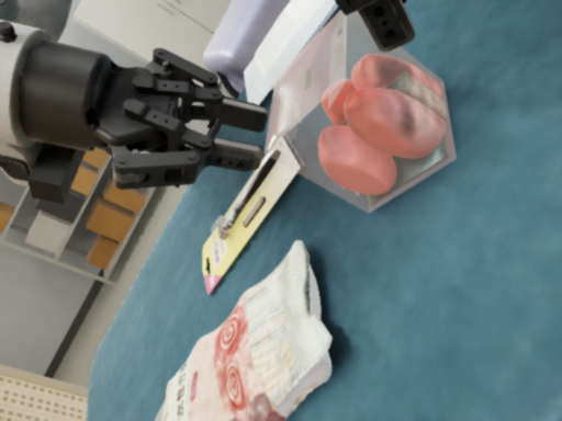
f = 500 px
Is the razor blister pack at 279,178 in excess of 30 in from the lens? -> no
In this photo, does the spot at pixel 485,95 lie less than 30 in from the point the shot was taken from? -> yes
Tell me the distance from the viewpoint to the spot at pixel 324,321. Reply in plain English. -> The spot at pixel 324,321 sits about 14.9 in away.
